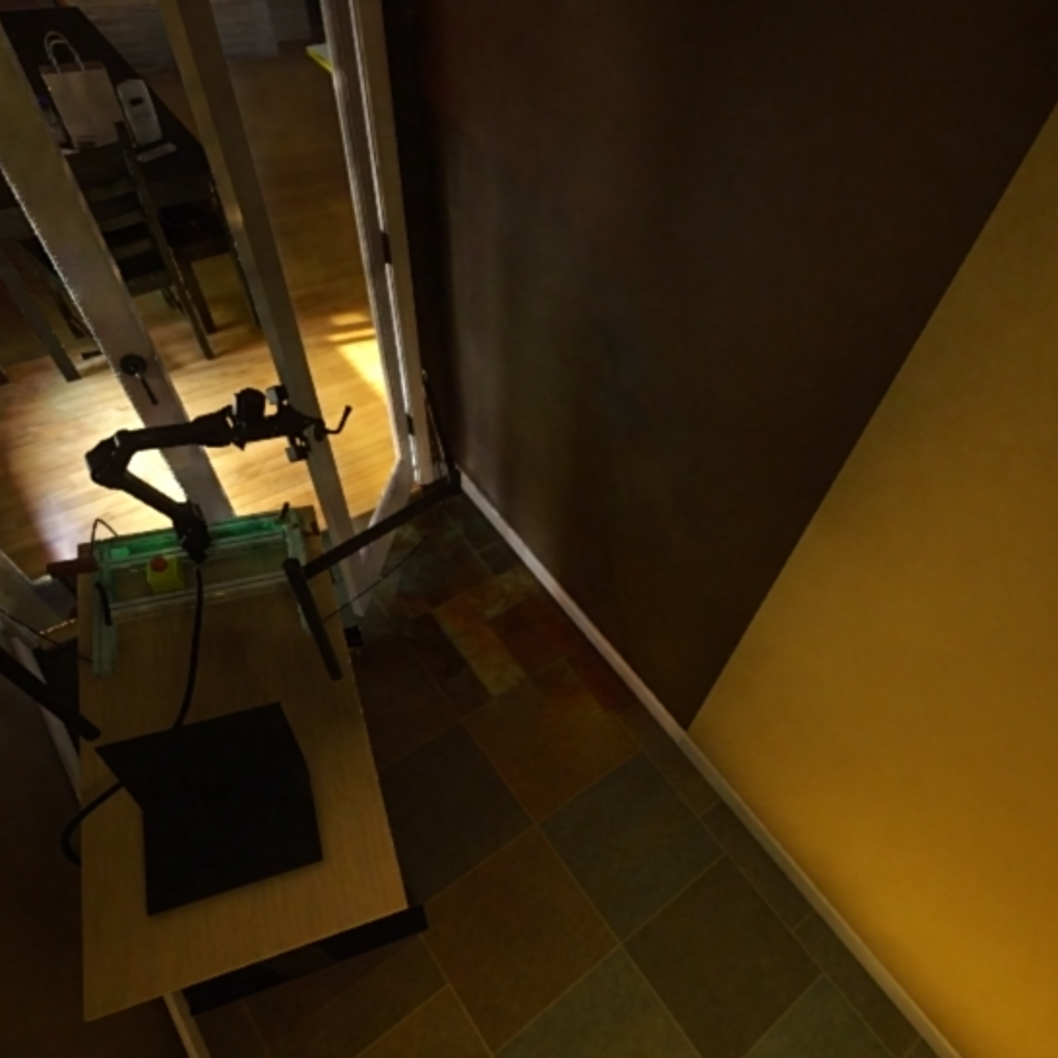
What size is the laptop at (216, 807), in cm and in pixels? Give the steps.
Real span ≈ 36.6 cm
Edges: (190, 723), (242, 887)
Span in pixels = √((242 − 190)² + (887 − 723)²) = 172 px
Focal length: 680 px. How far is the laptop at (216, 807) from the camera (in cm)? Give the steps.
Distance = focal length × real span ÷ span in pixels = 680 × 36.6 ÷ 172 = 144.7 cm
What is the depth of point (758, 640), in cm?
188.0
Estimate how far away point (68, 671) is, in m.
2.40
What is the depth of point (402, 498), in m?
2.88
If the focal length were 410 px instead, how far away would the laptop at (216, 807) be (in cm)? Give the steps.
Distance = focal length × real span ÷ span in pixels = 410 × 36.6 ÷ 172 = 87.2 cm
